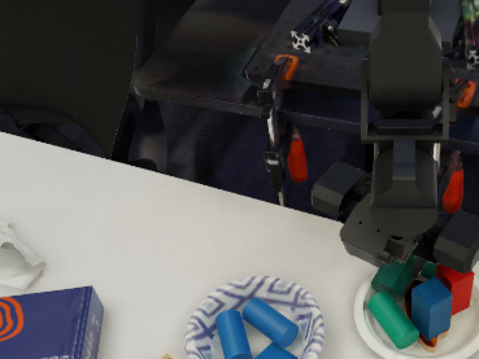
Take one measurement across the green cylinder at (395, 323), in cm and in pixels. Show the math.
Actual size ≈ 6.6 cm
Edge pixels: (374, 295), (411, 344)
Apparent size = sqrt((411 - 374)^2 + (344 - 295)^2) = 61 px
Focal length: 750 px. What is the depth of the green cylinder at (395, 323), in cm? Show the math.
Distance from the camera = focal length * actual size / apparent size = 750 * 6.6 / 61 = 81.1 cm
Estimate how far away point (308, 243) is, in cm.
92.2
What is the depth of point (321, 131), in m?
2.20
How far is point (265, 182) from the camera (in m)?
2.07
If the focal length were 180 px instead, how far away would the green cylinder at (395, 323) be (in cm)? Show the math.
Distance from the camera = focal length * actual size / apparent size = 180 * 6.6 / 61 = 19.5 cm
